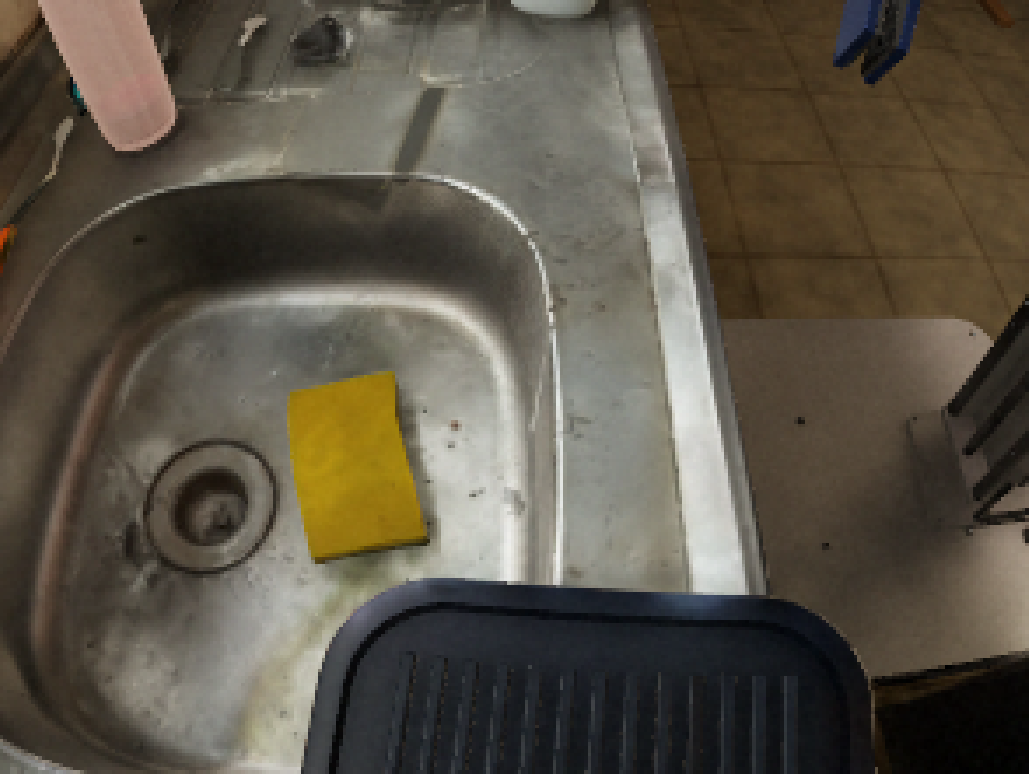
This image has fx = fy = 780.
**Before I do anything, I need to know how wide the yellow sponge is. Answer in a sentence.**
Side to side, the width of the yellow sponge is about 71 millimetres.

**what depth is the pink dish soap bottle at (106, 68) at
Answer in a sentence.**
Seen from the camera, the pink dish soap bottle at (106, 68) lies at a depth of 437 millimetres.

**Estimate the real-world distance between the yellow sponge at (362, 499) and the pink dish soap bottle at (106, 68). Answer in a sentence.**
The real-world distance between the yellow sponge at (362, 499) and the pink dish soap bottle at (106, 68) is approximately 325 millimetres.

